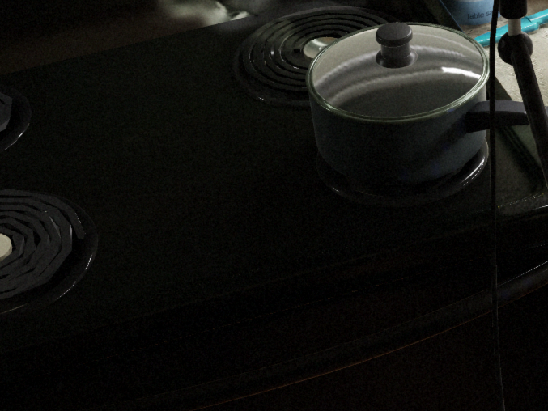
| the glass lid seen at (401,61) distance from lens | 1.63 meters |
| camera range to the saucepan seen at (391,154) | 1.61 meters |
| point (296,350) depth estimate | 1.61 meters |
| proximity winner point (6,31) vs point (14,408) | Point (14,408) |
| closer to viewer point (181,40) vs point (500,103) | Point (500,103) |
